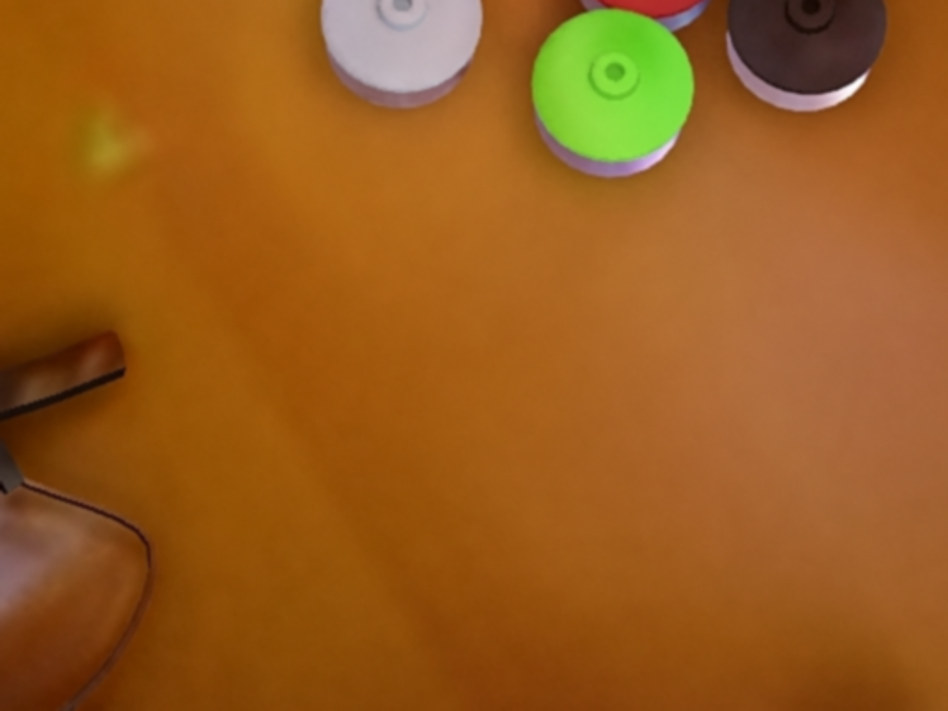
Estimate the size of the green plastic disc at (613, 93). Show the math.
True size ≈ 2.5 cm
Edges: (613, 9), (613, 175)
Size in the image = 175 − 9 = 166 px
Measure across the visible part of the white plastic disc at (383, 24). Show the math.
True size ≈ 2.4 cm
Edges: (321, 24), (480, 24)
Size in the image = 480 − 321 = 159 px
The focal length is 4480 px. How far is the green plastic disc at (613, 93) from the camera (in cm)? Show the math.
Distance from the camera = focal length × true size ÷ size in the image = 4480 × 2.5 ÷ 166 = 67.5 cm
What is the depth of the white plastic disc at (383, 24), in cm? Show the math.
Distance from the camera = focal length × true size ÷ size in the image = 4480 × 2.4 ÷ 159 = 67.6 cm
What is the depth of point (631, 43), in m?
0.681
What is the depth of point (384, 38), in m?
0.679
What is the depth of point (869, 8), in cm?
68.7
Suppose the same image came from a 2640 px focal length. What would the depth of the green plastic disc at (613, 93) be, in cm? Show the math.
Distance from the camera = focal length × true size ÷ size in the image = 2640 × 2.5 ÷ 166 = 39.8 cm
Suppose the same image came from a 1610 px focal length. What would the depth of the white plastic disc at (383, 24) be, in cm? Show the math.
Distance from the camera = focal length × true size ÷ size in the image = 1610 × 2.4 ÷ 159 = 24.3 cm
